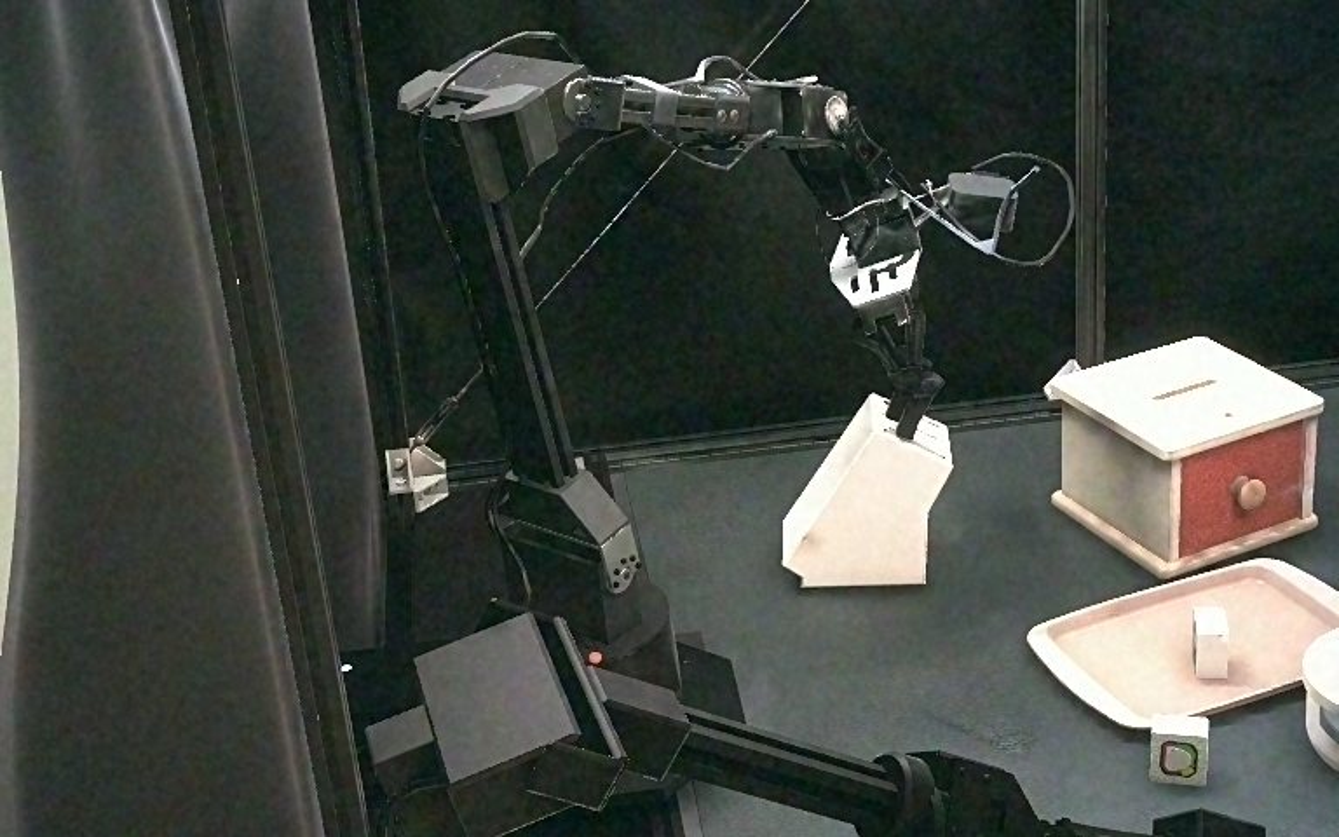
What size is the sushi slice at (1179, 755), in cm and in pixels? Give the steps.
Real size ≈ 4.3 cm
Edge pixels: (1179, 717), (1179, 784)
Apparent size = 784 − 717 = 67 px
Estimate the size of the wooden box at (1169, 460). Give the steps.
Real size ≈ 21.9 cm
Edge pixels: (1051, 496), (1317, 417)
Apparent size = √((1317 − 1051)² + (496 − 417)²) = 277 px
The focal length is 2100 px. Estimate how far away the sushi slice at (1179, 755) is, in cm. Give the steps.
Distance from the camera = focal length × real size / apparent size = 2100 × 4.3 / 67 = 134.8 cm
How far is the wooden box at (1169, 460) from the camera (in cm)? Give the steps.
Distance from the camera = focal length × real size / apparent size = 2100 × 21.9 / 277 = 166.0 cm
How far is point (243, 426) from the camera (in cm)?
95.7
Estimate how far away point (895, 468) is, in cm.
155.2
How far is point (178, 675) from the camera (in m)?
0.901
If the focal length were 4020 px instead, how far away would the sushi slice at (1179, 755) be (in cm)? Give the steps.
Distance from the camera = focal length × real size / apparent size = 4020 × 4.3 / 67 = 258.0 cm
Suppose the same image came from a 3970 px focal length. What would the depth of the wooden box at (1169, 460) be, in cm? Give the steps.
Distance from the camera = focal length × real size / apparent size = 3970 × 21.9 / 277 = 313.9 cm
